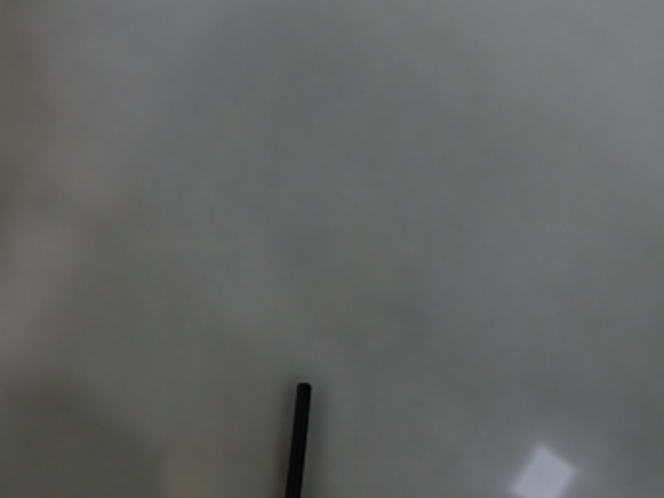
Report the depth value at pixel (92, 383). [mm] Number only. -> 146
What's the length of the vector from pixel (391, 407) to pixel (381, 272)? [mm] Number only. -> 41
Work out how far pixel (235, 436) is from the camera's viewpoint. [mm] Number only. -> 152
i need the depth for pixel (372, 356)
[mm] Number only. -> 162
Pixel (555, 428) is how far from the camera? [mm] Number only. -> 171
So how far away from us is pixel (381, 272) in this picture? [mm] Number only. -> 165
